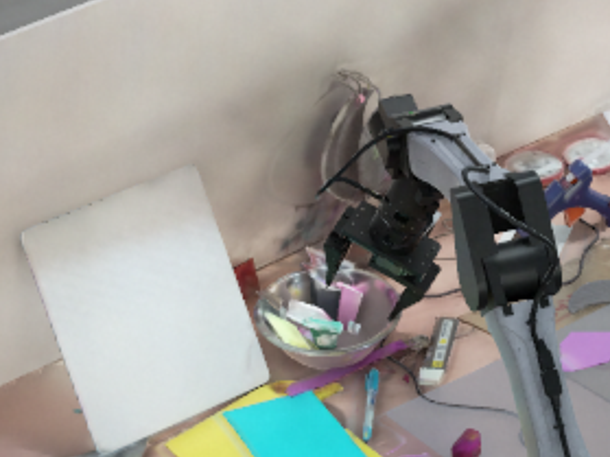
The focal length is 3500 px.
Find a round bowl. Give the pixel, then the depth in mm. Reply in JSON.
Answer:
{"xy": [372, 324], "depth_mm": 3987}

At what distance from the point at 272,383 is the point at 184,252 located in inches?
7.04

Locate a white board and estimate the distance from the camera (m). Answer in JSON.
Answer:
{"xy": [132, 357], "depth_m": 3.832}

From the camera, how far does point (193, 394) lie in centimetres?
386.7

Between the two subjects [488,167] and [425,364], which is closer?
[488,167]

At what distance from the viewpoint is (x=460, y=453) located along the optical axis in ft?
12.344

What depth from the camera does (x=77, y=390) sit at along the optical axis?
3.790 m

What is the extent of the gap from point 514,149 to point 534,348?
0.849 metres

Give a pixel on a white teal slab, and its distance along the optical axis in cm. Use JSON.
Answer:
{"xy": [315, 315], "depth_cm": 395.5}

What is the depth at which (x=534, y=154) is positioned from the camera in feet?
14.051

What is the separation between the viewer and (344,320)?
13.106 feet

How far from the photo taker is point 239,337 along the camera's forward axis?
3909 mm

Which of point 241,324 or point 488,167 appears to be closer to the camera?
point 488,167

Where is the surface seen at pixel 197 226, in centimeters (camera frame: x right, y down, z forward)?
(-11.9, -0.2, 389.8)

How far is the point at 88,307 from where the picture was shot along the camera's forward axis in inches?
150.14

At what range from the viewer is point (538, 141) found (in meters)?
4.328

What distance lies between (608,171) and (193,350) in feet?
2.149

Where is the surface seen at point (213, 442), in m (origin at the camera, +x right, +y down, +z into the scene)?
(-0.100, 0.234, 3.831)

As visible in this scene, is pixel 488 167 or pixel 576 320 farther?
pixel 576 320

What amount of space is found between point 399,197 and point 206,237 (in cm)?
25.4
